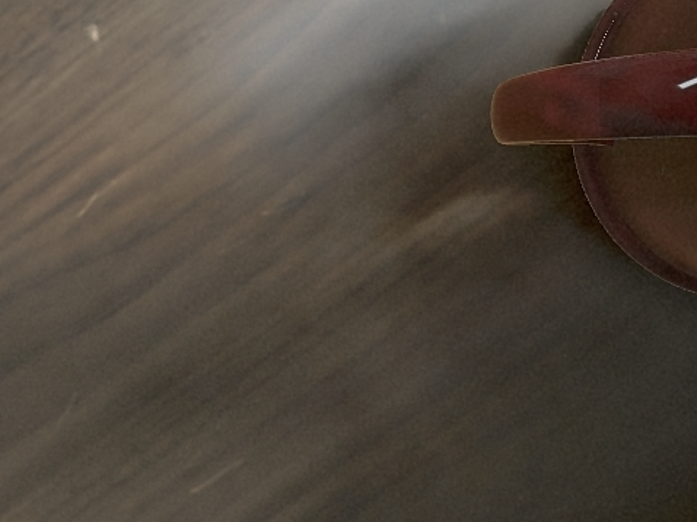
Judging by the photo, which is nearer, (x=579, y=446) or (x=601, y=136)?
(x=601, y=136)

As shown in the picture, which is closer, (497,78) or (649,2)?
(649,2)

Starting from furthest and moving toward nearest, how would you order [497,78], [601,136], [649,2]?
[497,78] → [649,2] → [601,136]

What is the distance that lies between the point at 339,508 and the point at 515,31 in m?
0.141

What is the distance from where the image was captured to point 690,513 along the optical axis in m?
0.183

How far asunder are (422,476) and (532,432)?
1.32 inches

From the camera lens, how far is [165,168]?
0.563 ft

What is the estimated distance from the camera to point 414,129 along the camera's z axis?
6.66 inches

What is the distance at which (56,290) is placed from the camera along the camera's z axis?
17.7cm

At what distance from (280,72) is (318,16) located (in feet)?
0.058

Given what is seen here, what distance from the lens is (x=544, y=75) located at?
10.3cm

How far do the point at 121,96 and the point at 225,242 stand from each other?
4.9cm

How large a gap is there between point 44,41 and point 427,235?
0.385 feet

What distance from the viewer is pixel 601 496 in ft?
0.600

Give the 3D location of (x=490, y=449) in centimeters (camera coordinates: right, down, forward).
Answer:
(4.0, 5.3, 18.1)

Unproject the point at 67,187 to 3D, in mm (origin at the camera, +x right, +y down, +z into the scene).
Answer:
(-78, -21, 173)

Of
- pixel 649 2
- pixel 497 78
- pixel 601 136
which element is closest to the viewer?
pixel 601 136

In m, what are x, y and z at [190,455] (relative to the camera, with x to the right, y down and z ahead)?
(-0.046, 0.056, 0.183)

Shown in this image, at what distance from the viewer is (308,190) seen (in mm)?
172

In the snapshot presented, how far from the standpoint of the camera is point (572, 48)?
166 millimetres

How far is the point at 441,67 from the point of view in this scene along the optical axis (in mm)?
167

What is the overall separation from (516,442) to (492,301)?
4.1 cm

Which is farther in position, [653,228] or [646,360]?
[646,360]
